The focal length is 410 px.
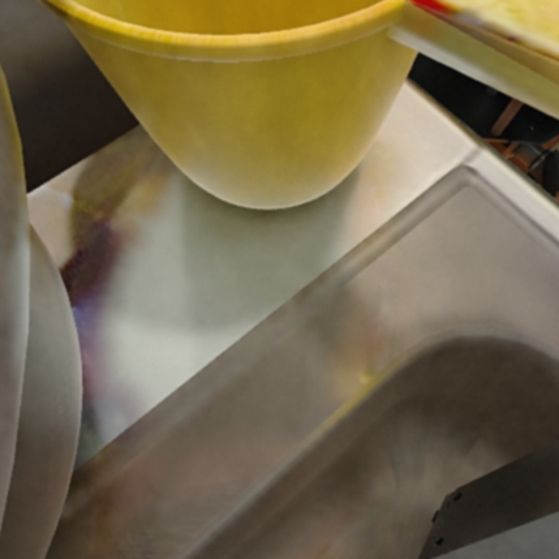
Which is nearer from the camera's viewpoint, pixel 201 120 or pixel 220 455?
pixel 201 120

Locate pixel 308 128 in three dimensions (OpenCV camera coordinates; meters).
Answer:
(0.010, -0.051, 0.134)

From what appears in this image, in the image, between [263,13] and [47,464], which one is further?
[263,13]

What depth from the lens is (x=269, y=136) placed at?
5.30 inches

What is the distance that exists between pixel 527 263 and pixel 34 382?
0.710 ft

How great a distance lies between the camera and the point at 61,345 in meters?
0.131

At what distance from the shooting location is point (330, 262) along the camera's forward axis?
0.711ft

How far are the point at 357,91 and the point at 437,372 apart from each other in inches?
6.88

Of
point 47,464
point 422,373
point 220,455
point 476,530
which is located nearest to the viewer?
point 47,464

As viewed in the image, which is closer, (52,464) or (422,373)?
(52,464)

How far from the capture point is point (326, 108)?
4.96 inches

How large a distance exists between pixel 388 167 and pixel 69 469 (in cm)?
20.0

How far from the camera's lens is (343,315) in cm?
20.8

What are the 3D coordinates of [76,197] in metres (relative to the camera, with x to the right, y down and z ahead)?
(-0.116, -0.048, 0.233)

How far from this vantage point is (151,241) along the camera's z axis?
0.224 meters

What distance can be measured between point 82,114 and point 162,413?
19.9 centimetres

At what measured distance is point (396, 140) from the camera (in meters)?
0.235

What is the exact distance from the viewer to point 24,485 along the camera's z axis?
10.4 cm

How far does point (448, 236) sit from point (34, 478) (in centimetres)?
19.7

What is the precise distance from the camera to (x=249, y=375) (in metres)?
0.202

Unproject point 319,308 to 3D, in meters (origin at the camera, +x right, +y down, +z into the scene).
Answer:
(0.020, 0.013, 0.209)

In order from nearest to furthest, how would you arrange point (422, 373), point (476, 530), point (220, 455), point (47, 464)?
point (47, 464) → point (476, 530) → point (220, 455) → point (422, 373)

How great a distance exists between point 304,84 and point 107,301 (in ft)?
0.513
